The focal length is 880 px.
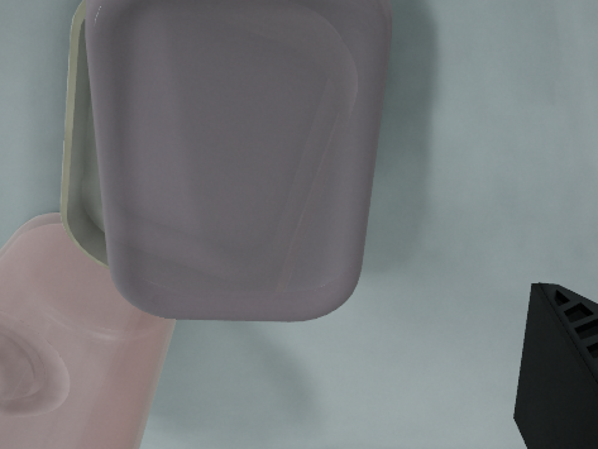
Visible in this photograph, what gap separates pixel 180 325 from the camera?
0.31 metres

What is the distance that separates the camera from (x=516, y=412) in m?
0.16

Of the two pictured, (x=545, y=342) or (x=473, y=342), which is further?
(x=473, y=342)

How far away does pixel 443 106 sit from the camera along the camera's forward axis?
0.23 metres

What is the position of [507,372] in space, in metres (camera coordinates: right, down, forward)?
(0.068, 0.048, 0.287)

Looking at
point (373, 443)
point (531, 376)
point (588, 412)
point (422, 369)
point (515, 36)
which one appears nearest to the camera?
point (588, 412)

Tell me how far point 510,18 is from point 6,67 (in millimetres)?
139

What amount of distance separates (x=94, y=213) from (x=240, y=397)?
0.10m

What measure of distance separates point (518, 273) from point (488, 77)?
0.219 ft

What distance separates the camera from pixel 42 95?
254mm

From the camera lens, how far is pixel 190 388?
1.110 feet

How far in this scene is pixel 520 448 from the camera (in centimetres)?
30.5

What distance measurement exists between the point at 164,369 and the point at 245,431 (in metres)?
0.04

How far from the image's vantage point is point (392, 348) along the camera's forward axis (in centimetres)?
29.6

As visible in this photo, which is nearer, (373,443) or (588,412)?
(588,412)

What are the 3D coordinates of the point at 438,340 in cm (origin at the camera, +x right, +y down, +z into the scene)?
(4.5, 3.8, 28.7)

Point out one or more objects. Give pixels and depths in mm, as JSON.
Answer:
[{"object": "mauve soap container", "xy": [266, 210], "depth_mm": 217}]

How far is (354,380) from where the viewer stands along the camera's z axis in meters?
0.31
